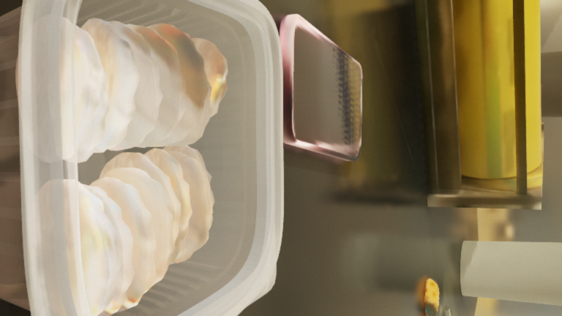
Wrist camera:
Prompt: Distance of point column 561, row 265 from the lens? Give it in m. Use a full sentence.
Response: The z-distance from the camera to point column 561, row 265 is 1.119 meters.

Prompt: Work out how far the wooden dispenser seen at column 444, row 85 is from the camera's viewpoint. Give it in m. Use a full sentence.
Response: The wooden dispenser seen at column 444, row 85 lies at roughly 0.832 meters from the camera.

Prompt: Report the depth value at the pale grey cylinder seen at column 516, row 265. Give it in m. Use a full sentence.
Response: The depth of the pale grey cylinder seen at column 516, row 265 is 1.146 meters.

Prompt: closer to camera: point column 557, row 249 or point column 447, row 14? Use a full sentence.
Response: In this photo, of point column 557, row 249 and point column 447, row 14, the one closer to the camera is point column 447, row 14.

